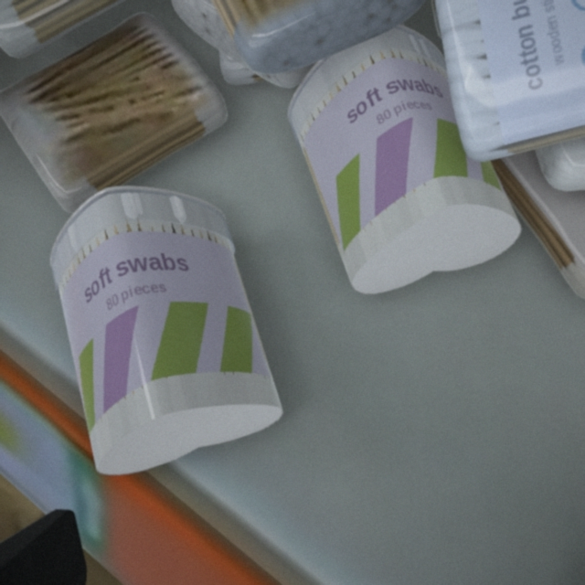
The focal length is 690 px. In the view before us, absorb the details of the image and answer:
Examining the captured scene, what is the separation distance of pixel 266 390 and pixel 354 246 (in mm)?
56

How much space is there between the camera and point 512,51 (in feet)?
0.65

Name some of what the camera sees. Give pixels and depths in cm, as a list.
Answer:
- heart swab container (164, 280): 20.6 cm

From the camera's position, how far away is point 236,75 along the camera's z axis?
277mm

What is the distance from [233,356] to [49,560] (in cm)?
11.3

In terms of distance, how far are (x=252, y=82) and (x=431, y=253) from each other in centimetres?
11.0

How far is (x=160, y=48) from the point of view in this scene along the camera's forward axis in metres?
0.27

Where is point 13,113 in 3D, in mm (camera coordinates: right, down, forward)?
(-107, -68, 265)

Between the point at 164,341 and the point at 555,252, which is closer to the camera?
the point at 164,341

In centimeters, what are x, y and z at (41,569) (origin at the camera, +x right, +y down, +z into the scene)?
(-3.4, 3.8, 9.5)

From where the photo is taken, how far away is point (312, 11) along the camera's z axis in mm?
210

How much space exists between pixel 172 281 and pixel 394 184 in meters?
0.07

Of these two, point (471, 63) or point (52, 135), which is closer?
point (471, 63)

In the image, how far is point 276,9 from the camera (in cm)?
21.1

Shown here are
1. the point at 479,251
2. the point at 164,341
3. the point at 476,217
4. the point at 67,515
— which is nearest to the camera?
the point at 67,515

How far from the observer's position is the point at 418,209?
0.682 feet

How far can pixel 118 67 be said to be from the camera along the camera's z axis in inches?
10.65

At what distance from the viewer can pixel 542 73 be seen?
196 mm
